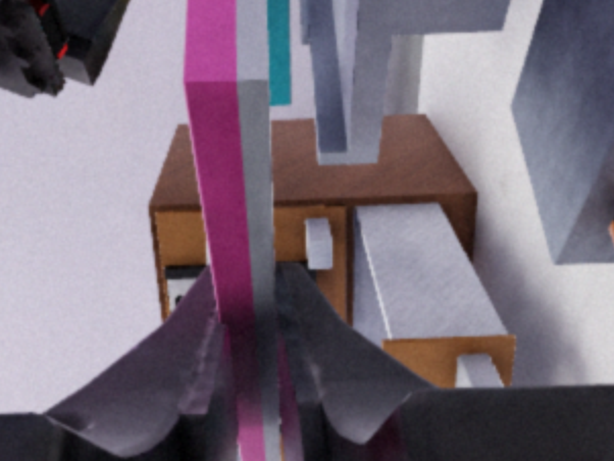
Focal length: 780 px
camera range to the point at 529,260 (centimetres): 39.8
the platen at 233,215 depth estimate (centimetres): 8.9
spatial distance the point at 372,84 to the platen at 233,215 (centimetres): 14.0
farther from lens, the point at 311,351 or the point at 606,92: point at 606,92
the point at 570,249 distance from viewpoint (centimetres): 22.2
